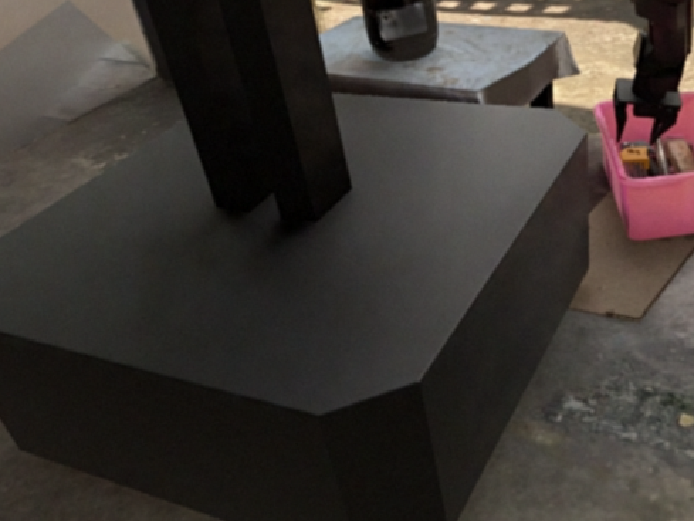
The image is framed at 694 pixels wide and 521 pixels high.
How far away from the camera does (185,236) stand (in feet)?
3.028

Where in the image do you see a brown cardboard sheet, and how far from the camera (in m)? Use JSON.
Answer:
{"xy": [632, 276], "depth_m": 1.080}

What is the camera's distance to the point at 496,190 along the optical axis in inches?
34.62

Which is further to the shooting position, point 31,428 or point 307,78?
point 31,428

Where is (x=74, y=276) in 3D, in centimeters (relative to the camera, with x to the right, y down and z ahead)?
(-29.0, 1.9, 89.3)

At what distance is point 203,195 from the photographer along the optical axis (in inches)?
39.48

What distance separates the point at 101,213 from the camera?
3.313ft

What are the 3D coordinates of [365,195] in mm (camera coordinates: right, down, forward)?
(23, -76, 927)

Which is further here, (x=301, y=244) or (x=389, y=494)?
(x=301, y=244)

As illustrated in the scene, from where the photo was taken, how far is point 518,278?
81.5 cm

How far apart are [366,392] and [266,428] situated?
0.327ft

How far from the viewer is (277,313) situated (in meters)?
0.762

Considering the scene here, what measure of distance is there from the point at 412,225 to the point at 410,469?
0.915 ft

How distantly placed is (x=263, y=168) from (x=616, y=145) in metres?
0.717

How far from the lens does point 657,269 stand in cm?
108.2

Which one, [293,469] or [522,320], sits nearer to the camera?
[293,469]

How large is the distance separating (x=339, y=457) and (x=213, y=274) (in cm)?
27.1

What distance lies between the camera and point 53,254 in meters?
0.943
